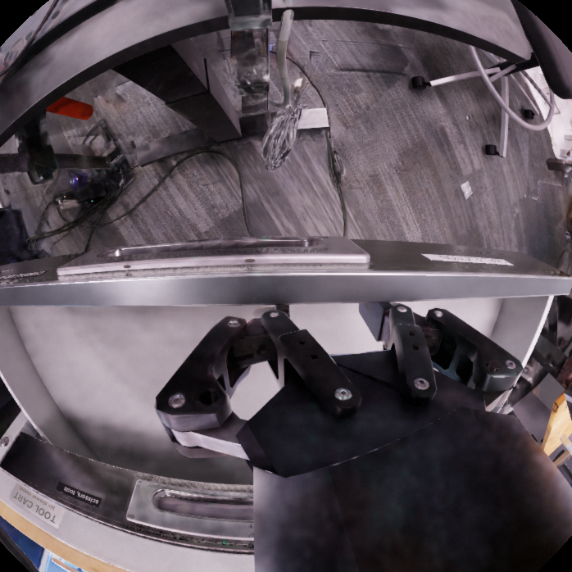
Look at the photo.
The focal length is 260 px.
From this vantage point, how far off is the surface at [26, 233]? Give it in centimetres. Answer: 77 cm
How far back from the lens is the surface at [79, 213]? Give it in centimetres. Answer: 77 cm
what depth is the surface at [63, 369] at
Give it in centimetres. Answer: 23 cm
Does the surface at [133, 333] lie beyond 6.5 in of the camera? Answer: yes
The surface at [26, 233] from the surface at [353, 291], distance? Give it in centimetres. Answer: 143 cm
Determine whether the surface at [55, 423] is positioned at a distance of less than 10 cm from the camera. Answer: no
